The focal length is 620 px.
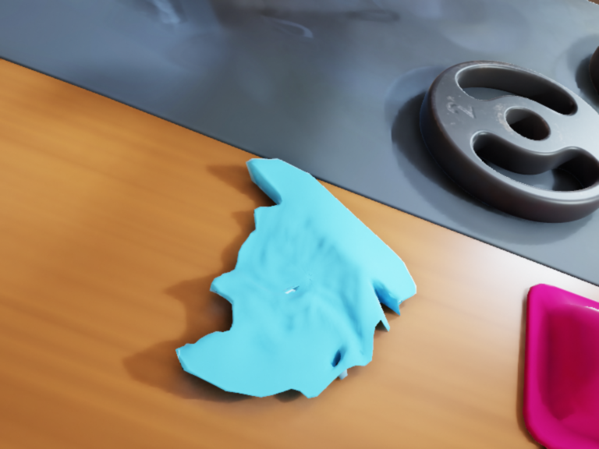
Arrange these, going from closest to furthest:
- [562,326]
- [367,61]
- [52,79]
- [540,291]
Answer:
[562,326] → [540,291] → [52,79] → [367,61]

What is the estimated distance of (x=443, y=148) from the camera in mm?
404

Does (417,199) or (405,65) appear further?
(405,65)

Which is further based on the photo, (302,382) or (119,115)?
(119,115)

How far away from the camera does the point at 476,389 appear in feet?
1.04

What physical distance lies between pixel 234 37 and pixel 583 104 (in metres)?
0.26

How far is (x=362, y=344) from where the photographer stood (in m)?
0.31

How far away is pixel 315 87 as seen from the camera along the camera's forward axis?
0.44m

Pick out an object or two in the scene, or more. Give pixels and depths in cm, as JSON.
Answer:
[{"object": "dark grey weight plate", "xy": [457, 133], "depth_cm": 40.6}, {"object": "light blue cloth", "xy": [300, 297], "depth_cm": 31.4}]

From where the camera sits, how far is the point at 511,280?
37.0 cm

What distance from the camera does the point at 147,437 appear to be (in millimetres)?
268

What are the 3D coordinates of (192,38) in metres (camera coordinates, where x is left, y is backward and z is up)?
(0.077, -0.443, 0.134)

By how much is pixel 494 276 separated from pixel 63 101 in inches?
11.15

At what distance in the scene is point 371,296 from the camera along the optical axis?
0.32 meters

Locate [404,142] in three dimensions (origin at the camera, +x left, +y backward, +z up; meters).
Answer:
(-0.072, -0.424, 0.057)

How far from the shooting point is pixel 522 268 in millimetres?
378

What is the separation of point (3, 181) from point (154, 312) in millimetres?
114
